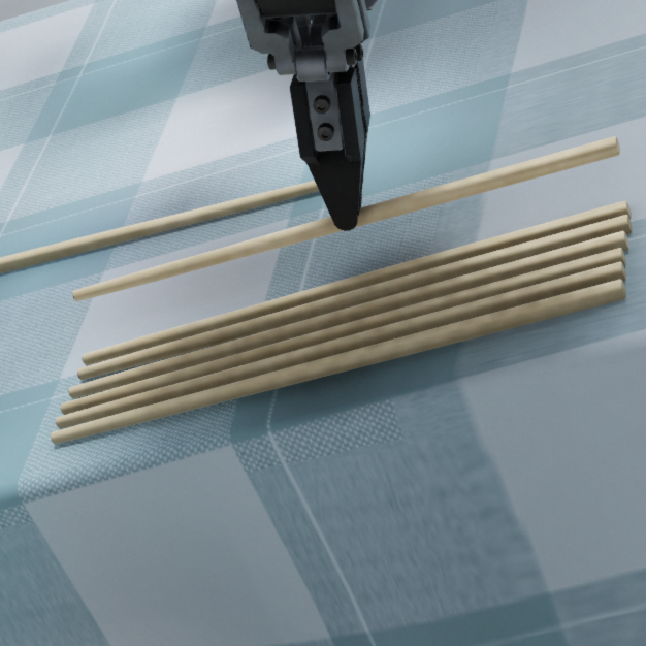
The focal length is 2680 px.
<question>Is the spot at pixel (356, 14) at less than 40cm from the camera? (yes/no)</question>
<answer>no</answer>
<question>Compute the depth of the wooden chopstick located at (536, 170) in camera coordinates. Roughly is fine.</question>
<answer>Depth: 88cm.</answer>
<question>Along the viewing direction, how far away is the spot at pixel (257, 30)? Roughly is fine.</question>
<answer>Somewhere near 84cm.</answer>
